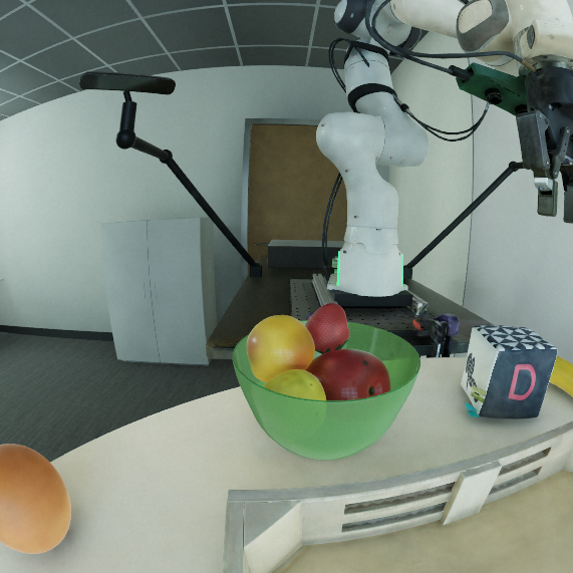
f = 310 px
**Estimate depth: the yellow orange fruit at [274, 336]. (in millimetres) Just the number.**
248

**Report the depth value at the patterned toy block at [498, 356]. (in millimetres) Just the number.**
238

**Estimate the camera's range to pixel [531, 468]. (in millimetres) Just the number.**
148

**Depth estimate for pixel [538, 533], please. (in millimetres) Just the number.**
111

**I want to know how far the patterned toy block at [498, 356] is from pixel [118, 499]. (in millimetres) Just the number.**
346

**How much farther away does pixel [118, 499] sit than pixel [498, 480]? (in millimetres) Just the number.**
28

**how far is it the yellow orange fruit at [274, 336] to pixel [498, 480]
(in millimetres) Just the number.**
202

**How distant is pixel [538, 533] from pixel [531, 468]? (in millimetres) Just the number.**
52

